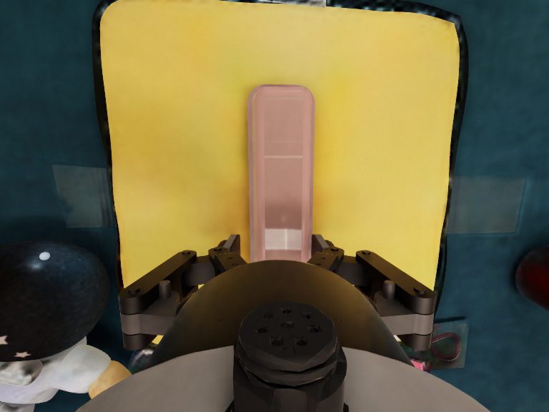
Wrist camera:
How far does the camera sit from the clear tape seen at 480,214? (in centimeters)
The clear tape seen at 480,214 sits about 23.6 cm away.

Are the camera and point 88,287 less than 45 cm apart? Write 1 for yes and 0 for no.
1

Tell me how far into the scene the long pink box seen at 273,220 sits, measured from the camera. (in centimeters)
19.6 cm or so.

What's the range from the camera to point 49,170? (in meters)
Looks like 0.210 m.

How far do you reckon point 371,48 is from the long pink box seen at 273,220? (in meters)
The distance is about 0.157 m.

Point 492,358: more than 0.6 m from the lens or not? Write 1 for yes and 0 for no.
0

